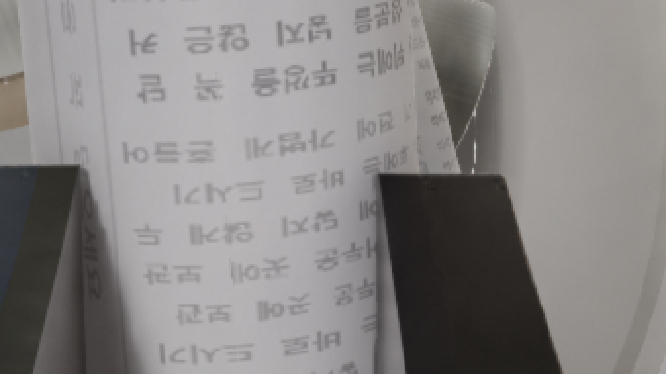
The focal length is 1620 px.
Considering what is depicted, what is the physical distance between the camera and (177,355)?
0.092 m

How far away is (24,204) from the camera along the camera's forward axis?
0.286 ft

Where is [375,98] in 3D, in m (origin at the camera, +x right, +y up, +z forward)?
(0.002, 0.005, 0.093)

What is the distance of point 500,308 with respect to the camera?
8.0cm

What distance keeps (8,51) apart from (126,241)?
7.3 centimetres

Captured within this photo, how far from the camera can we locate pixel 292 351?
92mm

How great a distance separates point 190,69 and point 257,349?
0.017 meters

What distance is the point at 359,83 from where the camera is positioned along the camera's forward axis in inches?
3.61

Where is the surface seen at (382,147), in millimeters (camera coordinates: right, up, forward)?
(3, 2, 94)

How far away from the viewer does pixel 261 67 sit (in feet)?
0.289

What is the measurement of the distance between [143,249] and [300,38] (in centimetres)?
1.5

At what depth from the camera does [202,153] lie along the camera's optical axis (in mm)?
89

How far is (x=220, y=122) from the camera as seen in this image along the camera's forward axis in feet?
0.290

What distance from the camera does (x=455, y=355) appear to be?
2.98 inches

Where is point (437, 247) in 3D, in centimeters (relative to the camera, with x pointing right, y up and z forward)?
(0.5, -0.3, 8.5)

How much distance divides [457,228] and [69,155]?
23 millimetres
